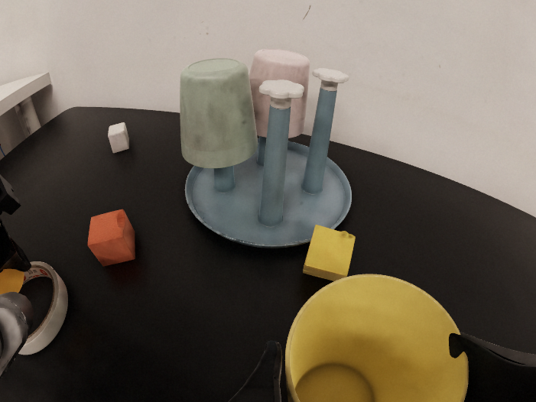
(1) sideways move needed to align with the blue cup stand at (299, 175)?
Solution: left 1.0 centimeters
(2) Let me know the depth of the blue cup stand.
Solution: 32.1 centimeters
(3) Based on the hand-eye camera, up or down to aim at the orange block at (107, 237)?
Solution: up
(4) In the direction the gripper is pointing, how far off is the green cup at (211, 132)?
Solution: 12.2 centimeters
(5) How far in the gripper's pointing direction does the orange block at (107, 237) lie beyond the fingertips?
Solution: 10.3 centimeters
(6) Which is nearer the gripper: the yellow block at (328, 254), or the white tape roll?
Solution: the yellow block
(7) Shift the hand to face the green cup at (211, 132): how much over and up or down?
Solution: left 9.1 centimeters / up 11.8 centimeters
